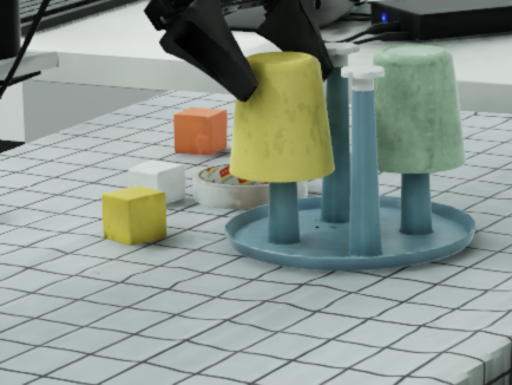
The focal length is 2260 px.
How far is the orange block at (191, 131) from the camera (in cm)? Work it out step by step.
Physical size ≈ 4.6 cm
Endpoints: (173, 131), (226, 131)
Size in the image = 226 - 173 = 53 px
Depth = focal length * physical size / size in the image = 2260 * 4.6 / 53 = 196.2 cm
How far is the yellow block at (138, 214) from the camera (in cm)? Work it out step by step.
Physical size ≈ 4.6 cm
Endpoints: (102, 216), (166, 214)
Size in the image = sqrt((166 - 102)^2 + (216 - 214)^2) = 64 px
Depth = focal length * physical size / size in the image = 2260 * 4.6 / 64 = 162.4 cm
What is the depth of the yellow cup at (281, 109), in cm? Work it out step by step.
Physical size ≈ 9.8 cm
Endpoints: (281, 51), (281, 183)
Size in the image = 183 - 51 = 132 px
Depth = focal length * physical size / size in the image = 2260 * 9.8 / 132 = 167.8 cm
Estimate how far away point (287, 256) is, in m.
1.56
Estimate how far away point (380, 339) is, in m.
1.41
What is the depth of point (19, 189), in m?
1.81
